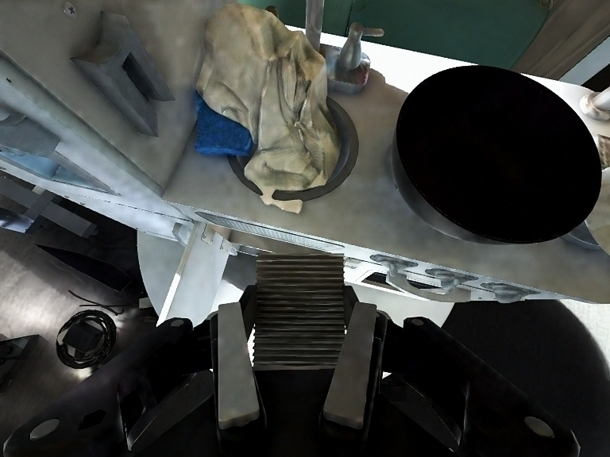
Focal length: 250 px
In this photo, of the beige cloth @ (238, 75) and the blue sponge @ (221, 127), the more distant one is the blue sponge.
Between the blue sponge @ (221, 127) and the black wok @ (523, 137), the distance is 32.2 cm.
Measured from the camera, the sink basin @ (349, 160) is 30.1 cm away.
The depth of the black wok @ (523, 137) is 25.4 cm.
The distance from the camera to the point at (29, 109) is 15.9 cm.
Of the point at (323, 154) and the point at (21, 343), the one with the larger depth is the point at (21, 343).
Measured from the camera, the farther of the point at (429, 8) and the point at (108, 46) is the point at (429, 8).
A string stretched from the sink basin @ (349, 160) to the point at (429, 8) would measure 119.5 cm.
